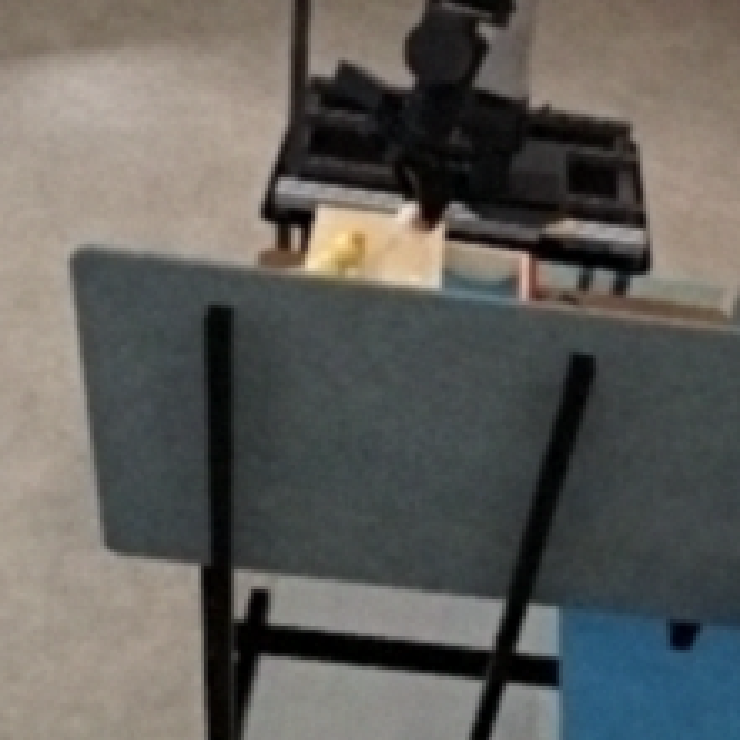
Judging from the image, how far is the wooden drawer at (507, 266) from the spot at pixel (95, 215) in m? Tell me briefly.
Just about 1.48 meters.
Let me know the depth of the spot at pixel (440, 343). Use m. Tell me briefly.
Estimated at 0.98 meters.
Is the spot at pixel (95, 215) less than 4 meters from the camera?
Yes
